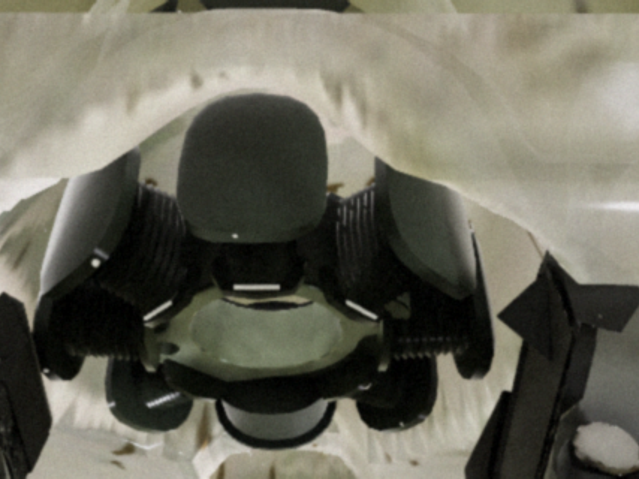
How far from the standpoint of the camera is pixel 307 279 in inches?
4.53

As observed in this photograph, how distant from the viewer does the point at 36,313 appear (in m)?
0.119

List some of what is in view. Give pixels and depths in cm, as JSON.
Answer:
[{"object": "black hub", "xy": [159, 276], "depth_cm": 10.9}]

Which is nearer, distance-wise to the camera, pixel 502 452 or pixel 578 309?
pixel 578 309

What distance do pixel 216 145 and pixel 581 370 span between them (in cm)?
6.0

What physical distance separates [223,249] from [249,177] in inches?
0.58

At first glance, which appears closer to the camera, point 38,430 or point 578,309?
point 578,309

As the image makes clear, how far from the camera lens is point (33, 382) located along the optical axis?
11.5 centimetres

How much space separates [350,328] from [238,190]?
44 millimetres

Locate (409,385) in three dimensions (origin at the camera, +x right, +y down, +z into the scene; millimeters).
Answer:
(20, 32, 147)

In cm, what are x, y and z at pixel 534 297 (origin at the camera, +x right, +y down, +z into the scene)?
(3.3, 0.9, 10.3)

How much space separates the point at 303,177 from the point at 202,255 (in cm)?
2.5

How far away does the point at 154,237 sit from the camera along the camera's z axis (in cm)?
11.0

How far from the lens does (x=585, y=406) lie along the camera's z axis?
88 millimetres

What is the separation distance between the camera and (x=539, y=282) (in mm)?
104

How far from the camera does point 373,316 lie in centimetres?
11.3

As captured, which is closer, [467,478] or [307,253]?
[307,253]

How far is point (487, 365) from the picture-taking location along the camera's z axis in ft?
0.404
